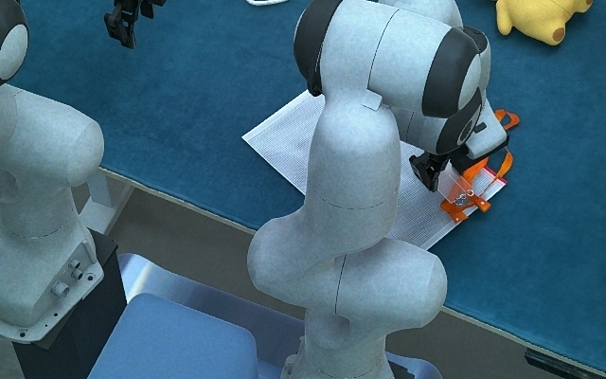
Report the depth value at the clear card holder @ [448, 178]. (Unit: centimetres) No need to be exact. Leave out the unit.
246
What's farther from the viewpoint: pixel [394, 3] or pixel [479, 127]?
pixel [479, 127]
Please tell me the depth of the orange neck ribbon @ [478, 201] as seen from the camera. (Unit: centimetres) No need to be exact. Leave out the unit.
244
